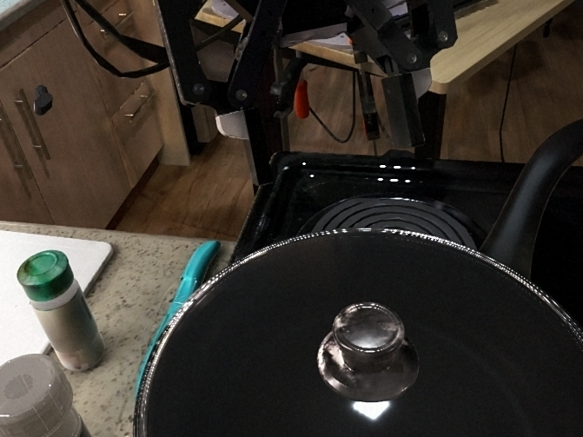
Tell me if pixel (196, 212) is farther away than the frying pan near (527, 209). Yes.
Tell me if the green capped spice jar near (65, 312) is farther away than pixel (46, 102). Yes.
Tell me if pixel (122, 79) is farther away than pixel (188, 248). Yes.
Tell me if pixel (40, 80) is farther away than pixel (549, 192). Yes.
What's the z-distance of pixel (76, 118) from the camera? [centimetres] Leave out the unit. 166.1
What distance is there between pixel (549, 192) and pixel (40, 80)? [centimetres] Leave out the unit. 139.9
Give the 3D distance separating the green capped spice jar near (65, 312) and the frying pan near (527, 209). [centimetres] Leave out the unit. 36.8
